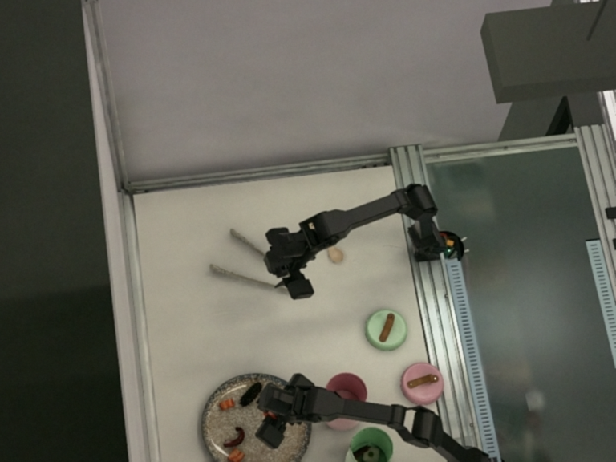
the surface at (370, 431) depth estimate - 12 feet
range the surface at (589, 267) to the pink round lid @ (414, 382) - 2 feet
the pink round lid @ (414, 382) camera depth - 12 feet
the black spiky food @ (249, 398) to the surface at (524, 441) dist - 2 feet
the surface at (524, 441) depth value - 12 feet
nearest pick (the surface at (589, 267), the surface at (91, 278)) - The surface at (589, 267)
the green round lid @ (378, 332) depth - 12 feet
the black spiky food @ (249, 398) camera range - 12 feet
